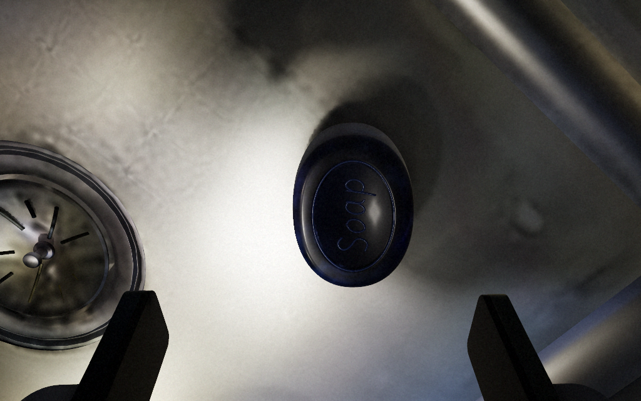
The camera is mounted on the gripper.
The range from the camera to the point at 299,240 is 221 millimetres.
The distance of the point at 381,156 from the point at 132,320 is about 122 millimetres.
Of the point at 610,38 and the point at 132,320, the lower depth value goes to the point at 132,320.
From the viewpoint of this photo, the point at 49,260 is 274 millimetres away.
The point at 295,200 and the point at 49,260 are 156 millimetres apart.
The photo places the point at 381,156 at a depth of 205 millimetres.
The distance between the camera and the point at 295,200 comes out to 214 millimetres.
